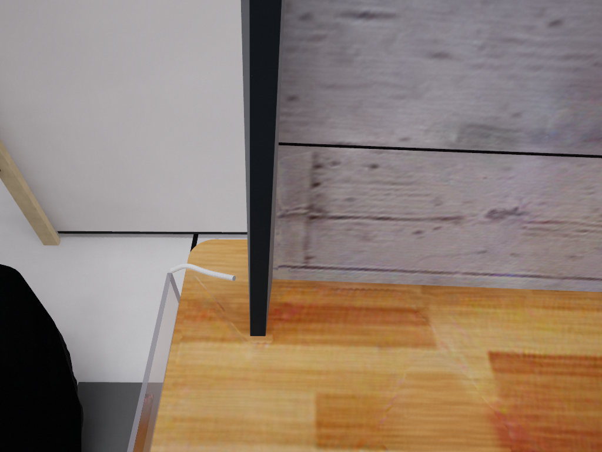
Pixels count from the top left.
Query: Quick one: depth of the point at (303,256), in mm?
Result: approx. 322 mm
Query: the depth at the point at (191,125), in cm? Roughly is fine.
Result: approx. 103 cm
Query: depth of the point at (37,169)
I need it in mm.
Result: approx. 1125 mm
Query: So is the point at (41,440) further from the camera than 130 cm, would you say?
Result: no
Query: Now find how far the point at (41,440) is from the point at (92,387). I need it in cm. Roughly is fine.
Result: approx. 23 cm
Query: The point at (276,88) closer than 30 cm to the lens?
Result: yes
